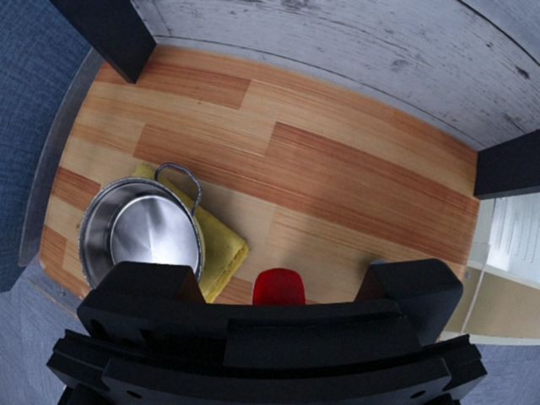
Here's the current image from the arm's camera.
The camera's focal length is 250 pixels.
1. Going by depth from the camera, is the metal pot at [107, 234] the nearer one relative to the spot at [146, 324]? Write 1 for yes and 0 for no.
0
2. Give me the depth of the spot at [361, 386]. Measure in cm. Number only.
2.4
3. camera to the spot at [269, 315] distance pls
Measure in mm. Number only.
36
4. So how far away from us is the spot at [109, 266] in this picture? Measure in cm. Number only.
17.1
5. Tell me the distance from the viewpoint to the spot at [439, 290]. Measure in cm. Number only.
3.9
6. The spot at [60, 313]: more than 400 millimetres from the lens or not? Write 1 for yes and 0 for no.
1
